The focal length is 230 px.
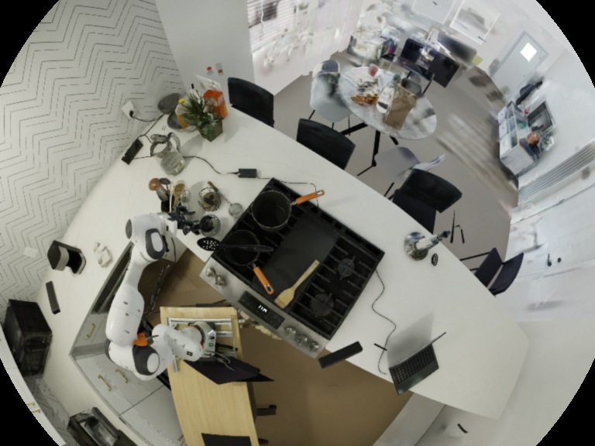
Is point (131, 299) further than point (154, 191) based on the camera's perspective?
No

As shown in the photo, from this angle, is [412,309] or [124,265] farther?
[124,265]

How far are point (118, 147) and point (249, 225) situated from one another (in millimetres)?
1224

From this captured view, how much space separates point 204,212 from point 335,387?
6.296 ft

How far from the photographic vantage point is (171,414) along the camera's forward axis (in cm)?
117.3

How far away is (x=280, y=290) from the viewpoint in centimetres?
108.7

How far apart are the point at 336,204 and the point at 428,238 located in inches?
21.94

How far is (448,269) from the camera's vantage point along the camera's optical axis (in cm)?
119.8

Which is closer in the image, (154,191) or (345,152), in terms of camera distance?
(154,191)

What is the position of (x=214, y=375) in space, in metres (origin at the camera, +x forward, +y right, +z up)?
(0.981, -0.453, -0.840)

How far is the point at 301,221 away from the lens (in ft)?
3.939

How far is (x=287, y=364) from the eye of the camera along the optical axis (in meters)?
1.772

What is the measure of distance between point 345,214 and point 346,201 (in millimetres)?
82

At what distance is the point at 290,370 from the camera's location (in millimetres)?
1754

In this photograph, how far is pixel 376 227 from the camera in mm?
1249

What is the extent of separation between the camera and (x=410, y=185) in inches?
57.23

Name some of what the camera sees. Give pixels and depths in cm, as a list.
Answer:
- glass jug (165,154): 107.4 cm
- stovetop (311,325): 103.8 cm
- dark saucepan (275,208): 120.4 cm
- potted plant (204,125): 117.4 cm
- griddle plate (282,275): 111.1 cm

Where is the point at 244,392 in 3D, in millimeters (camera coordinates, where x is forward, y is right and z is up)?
(1076, -323, -1031)
